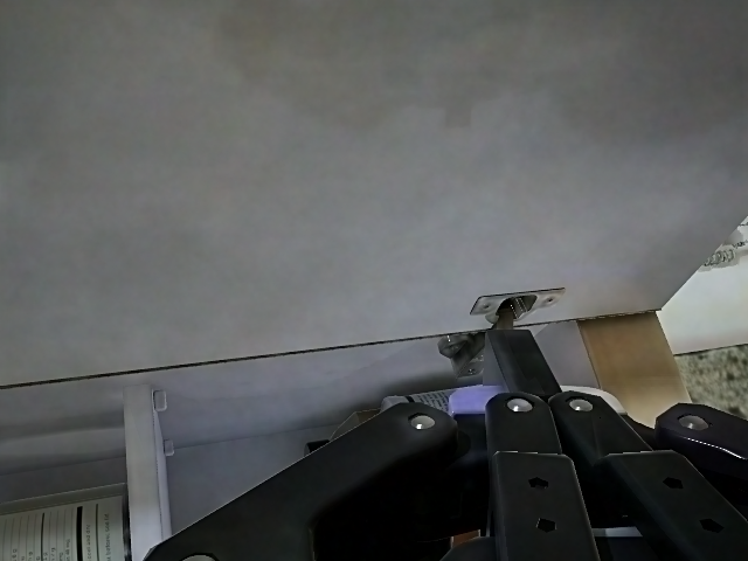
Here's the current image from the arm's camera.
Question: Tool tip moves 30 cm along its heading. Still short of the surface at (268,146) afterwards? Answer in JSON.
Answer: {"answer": false}

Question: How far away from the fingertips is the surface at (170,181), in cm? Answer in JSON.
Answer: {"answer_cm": 16.9}

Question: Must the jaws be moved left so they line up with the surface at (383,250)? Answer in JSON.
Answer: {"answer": true}

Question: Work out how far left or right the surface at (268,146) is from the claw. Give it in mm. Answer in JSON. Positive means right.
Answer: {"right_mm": -77}

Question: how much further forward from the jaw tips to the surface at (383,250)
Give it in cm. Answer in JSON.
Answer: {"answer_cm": 18.2}

